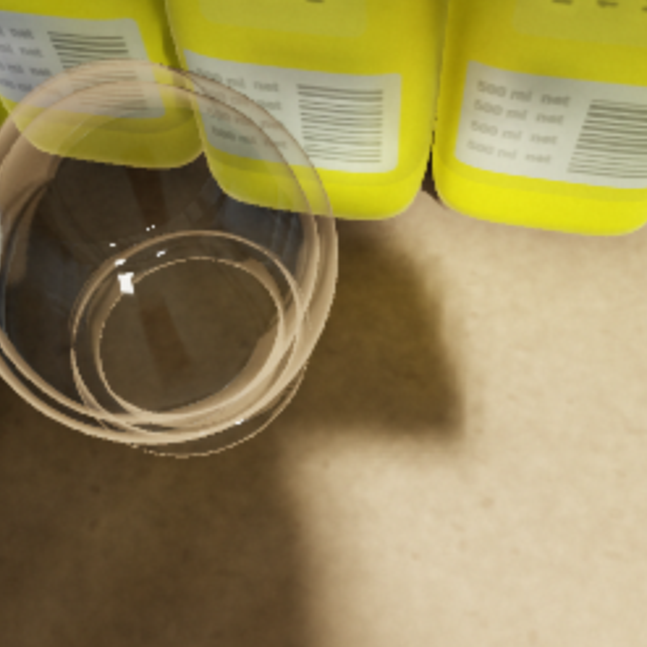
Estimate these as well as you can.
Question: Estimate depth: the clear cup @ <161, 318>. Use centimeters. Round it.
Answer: About 14 cm.

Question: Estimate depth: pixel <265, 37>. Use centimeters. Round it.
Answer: About 17 cm.

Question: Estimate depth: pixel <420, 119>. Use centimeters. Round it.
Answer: About 19 cm.

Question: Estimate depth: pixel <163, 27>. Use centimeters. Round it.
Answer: About 19 cm.

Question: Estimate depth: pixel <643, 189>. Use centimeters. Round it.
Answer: About 20 cm.

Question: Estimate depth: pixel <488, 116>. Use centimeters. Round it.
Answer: About 18 cm.

